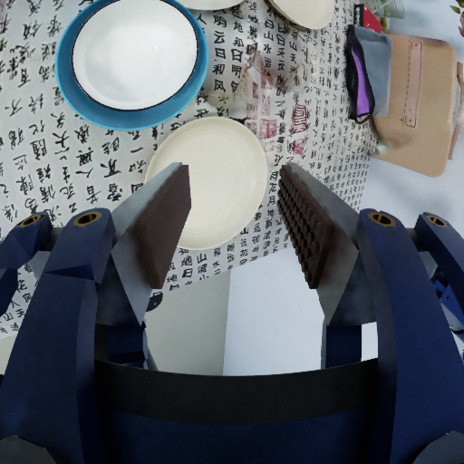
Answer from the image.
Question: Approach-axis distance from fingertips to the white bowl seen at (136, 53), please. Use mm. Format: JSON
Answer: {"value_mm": 151}

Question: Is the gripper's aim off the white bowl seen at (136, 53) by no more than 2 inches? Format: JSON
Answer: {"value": false}

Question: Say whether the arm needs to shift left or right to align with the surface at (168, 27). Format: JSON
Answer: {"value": "left"}

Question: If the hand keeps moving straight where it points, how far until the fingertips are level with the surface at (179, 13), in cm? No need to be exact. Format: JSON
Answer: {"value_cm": 12}

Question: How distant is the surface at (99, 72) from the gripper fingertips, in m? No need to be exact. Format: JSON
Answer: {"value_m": 0.21}

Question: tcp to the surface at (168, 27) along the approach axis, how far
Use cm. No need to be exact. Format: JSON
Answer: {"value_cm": 15}

